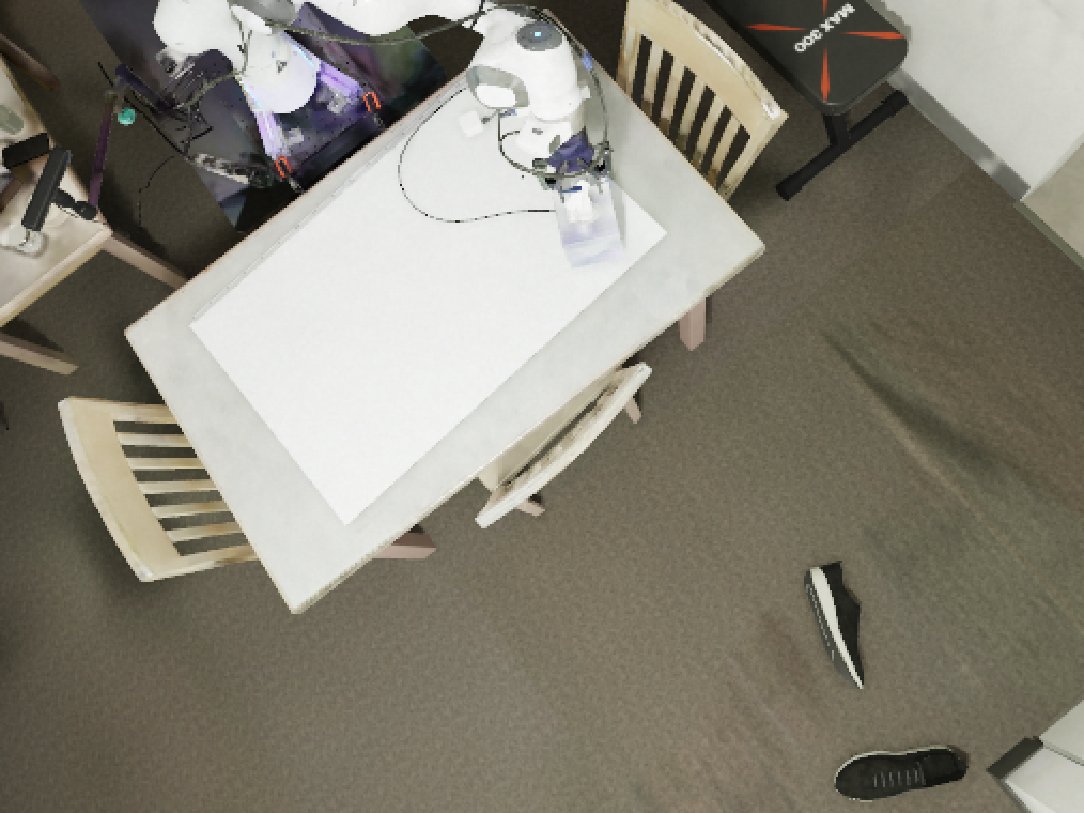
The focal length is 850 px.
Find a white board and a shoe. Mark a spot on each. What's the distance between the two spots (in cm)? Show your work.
White board: at (467, 309), depth ≈ 178.6 cm
Shoe: at (864, 784), depth ≈ 208.3 cm
Offset across the image ≈ 148.6 cm
Depth offset = 208.3 − 178.6 = 29.7 cm
Distance = √(offset across the image² + depth offset²) = √(148.6² + 29.7²) = 151.5 cm
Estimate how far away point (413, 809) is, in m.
2.291
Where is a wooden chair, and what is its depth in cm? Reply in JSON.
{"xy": [715, 63], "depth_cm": 171.5}
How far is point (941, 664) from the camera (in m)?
2.173
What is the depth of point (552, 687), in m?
2.308
